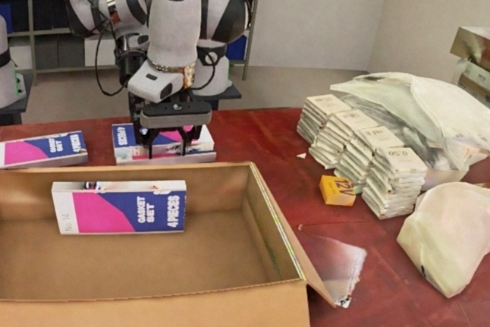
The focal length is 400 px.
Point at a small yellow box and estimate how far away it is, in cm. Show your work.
Pixel: (333, 186)
Edges: (321, 189), (354, 192)
Size in the image = sqrt((354 - 321)^2 + (192 - 189)^2) = 33 px
Real size ≈ 7.0 cm
Distance = focal length * real size / size in the image = 400 * 7.0 / 33 = 84.8 cm
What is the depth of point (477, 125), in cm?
91.0
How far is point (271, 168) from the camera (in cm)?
87.7
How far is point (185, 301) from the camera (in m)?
0.426
